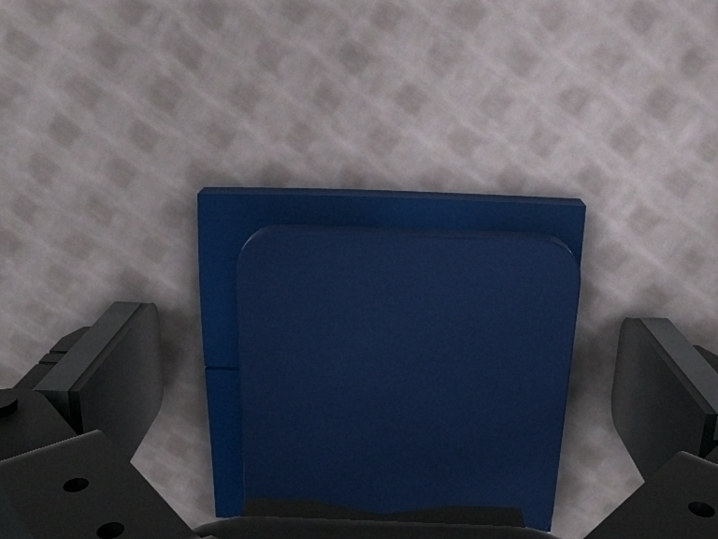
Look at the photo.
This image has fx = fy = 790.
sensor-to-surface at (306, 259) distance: 5.2 inches
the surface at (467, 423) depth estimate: 5.6 inches
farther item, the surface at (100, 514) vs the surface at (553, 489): the surface at (553, 489)
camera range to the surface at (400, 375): 5.5 inches
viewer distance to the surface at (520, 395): 5.5 inches
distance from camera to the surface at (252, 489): 5.8 inches
